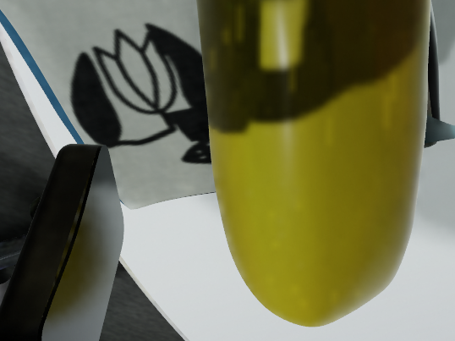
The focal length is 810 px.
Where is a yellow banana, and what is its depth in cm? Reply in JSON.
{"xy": [290, 112], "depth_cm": 12.3}
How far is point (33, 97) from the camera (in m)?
0.274
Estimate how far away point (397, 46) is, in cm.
12.3
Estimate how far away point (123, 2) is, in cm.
15.4
